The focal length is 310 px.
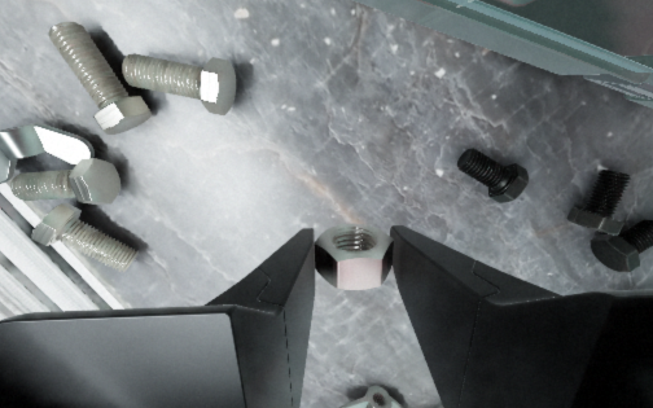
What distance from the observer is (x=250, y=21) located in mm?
149

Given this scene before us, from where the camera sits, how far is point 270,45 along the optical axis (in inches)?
6.01

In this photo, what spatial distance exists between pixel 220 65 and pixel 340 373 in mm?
222

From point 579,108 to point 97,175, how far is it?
254 mm

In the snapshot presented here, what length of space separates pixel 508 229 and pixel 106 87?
0.754 ft

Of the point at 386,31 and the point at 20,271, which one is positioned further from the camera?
the point at 20,271

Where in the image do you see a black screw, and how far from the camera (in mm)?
[612, 184], 171 mm

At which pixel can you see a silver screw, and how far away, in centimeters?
(105, 90), 14.2 centimeters

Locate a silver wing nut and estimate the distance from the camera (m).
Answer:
(31,134), 0.151 m

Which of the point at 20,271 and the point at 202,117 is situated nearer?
the point at 202,117

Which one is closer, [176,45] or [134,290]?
[176,45]

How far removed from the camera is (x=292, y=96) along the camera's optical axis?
0.162 metres

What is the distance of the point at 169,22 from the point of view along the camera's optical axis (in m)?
0.148

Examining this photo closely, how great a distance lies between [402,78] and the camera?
0.160 meters

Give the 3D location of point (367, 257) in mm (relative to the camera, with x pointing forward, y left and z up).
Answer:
(91, -12, -16)

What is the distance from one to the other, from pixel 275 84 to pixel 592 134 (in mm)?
176

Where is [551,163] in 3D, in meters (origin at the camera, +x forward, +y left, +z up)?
(0.179, -0.129, 0.023)

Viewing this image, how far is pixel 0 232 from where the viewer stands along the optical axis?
189 mm

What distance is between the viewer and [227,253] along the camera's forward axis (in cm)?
19.6

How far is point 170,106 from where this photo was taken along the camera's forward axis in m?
0.162
